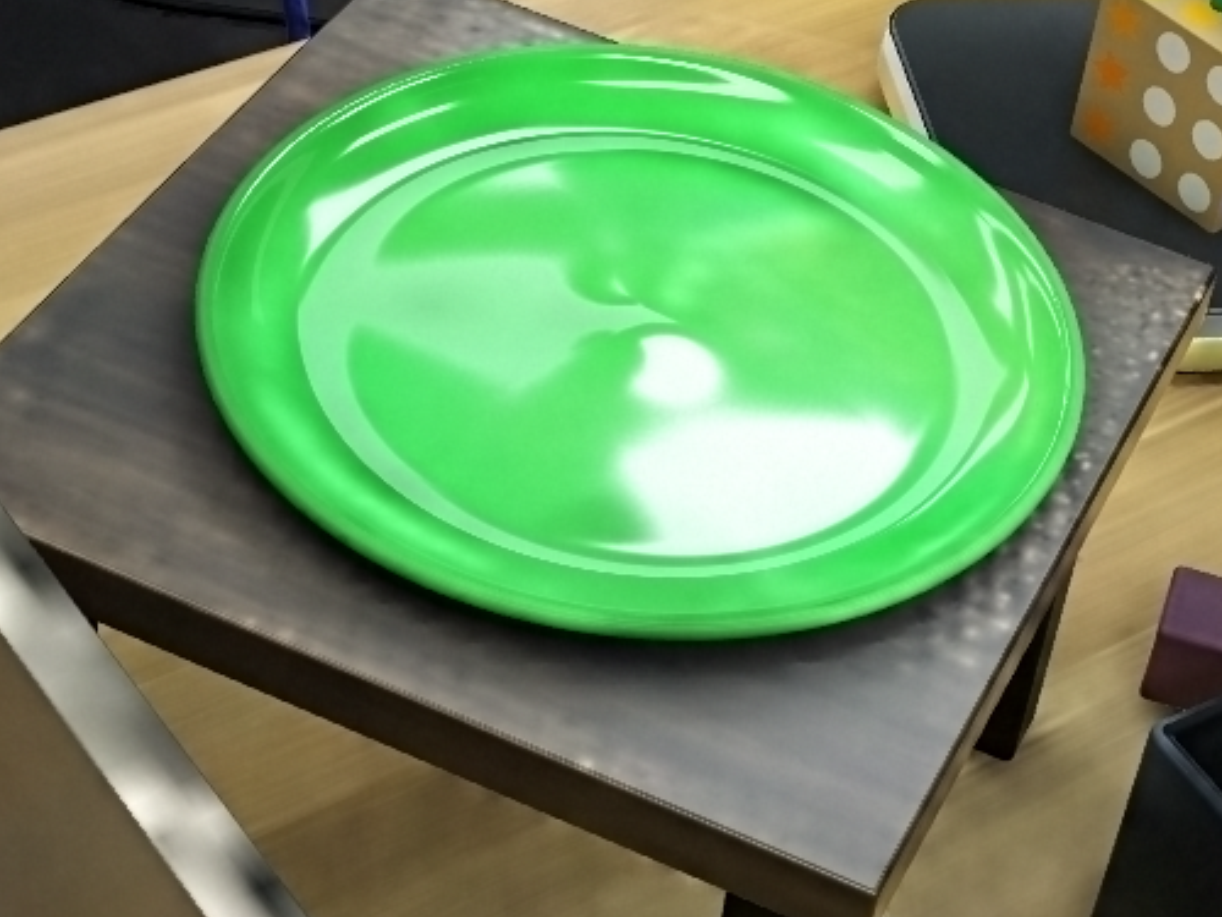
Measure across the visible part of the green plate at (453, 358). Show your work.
Real size ≈ 17.4 cm
Edge pixels: (197, 342), (1082, 342)
Size in pixels = 1082 - 197 = 885 px
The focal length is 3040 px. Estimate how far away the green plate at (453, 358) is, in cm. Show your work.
Distance from the camera = focal length * real size / size in pixels = 3040 * 17.4 / 885 = 59.8 cm
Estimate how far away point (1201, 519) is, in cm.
81.1
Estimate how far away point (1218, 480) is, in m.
0.823
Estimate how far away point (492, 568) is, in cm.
55.1
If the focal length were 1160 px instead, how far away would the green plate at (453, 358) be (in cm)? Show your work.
Distance from the camera = focal length * real size / size in pixels = 1160 * 17.4 / 885 = 22.8 cm
